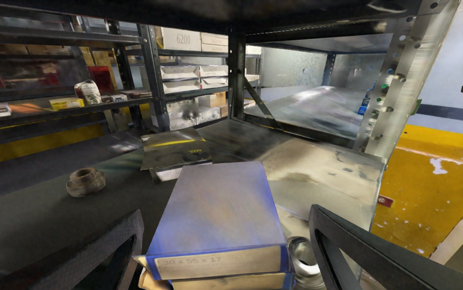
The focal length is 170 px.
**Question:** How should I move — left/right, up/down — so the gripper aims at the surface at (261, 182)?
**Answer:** right: 2.5 cm and up: 0.4 cm

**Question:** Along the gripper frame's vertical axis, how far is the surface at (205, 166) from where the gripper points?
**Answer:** up: 0.5 cm

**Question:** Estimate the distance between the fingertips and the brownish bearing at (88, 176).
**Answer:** 25.6 cm

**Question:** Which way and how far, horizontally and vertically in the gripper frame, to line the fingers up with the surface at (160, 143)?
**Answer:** left: 10.9 cm and down: 3.4 cm

